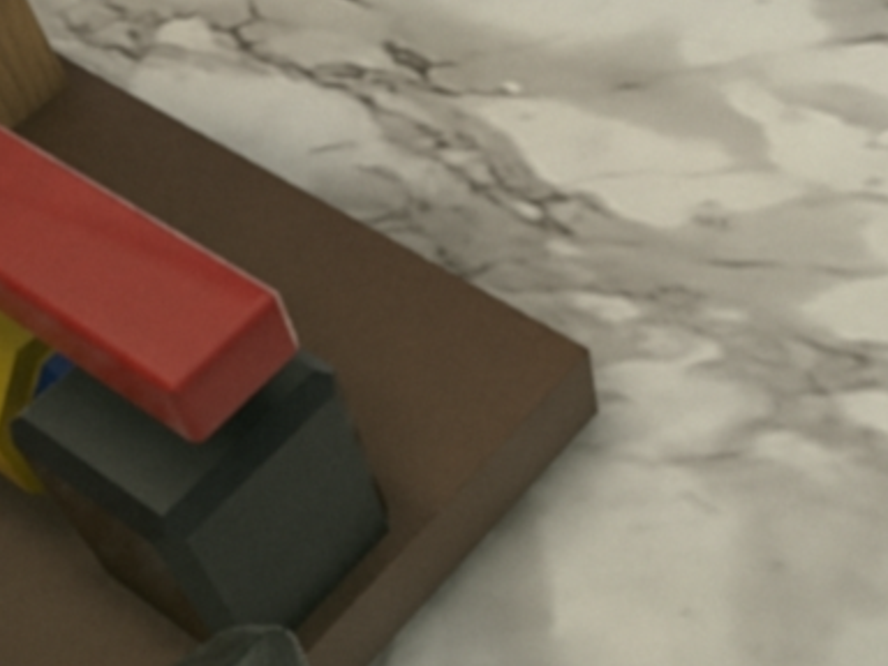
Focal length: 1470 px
How much further along its pointing direction must the tool tip go to reach the level of the surface at [385, 156]? Tell me briefly. -> The surface at [385, 156]: 161 mm.
Compute the lateral displacement of the surface at [385, 156] from the center of the fingertips. Tell me briefly. -> Something like 49 mm left.
